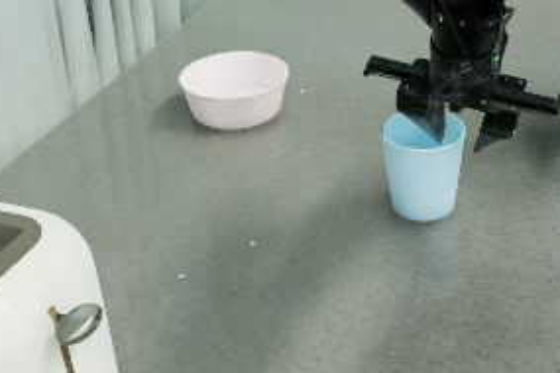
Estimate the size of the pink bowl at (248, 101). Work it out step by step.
True size ~ 10.9 cm
Edges: (182, 90), (282, 90)
Size in pixels = 282 - 182 = 100 px
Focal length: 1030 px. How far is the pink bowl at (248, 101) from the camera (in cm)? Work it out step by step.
Depth = focal length * true size / size in pixels = 1030 * 10.9 / 100 = 112.3 cm
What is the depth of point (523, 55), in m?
1.312
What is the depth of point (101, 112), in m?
1.183
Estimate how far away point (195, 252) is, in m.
0.931
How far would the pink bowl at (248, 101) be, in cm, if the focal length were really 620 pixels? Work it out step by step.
Depth = focal length * true size / size in pixels = 620 * 10.9 / 100 = 67.6 cm
